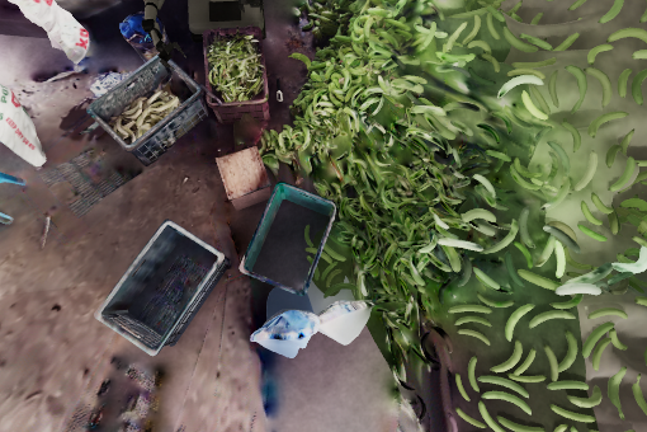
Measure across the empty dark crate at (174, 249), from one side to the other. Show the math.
Physical size ≈ 45.9 cm
Opposite edges: (129, 265), (197, 312)
Apparent size = √((197 − 129)² + (312 − 265)²) = 83 px
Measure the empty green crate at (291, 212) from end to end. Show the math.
Physical size ≈ 52.5 cm
Opposite edges: (271, 284), (308, 192)
Apparent size = √((308 − 271)² + (284 − 192)²) = 99 px
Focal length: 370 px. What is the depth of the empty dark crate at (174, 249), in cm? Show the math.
Distance from the camera = focal length × physical size / apparent size = 370 × 45.9 / 83 = 204.6 cm
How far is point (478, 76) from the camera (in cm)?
189.7
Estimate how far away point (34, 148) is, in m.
2.210
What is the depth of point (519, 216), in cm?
182.0
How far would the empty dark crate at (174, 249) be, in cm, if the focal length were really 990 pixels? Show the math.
Distance from the camera = focal length × physical size / apparent size = 990 × 45.9 / 83 = 547.5 cm
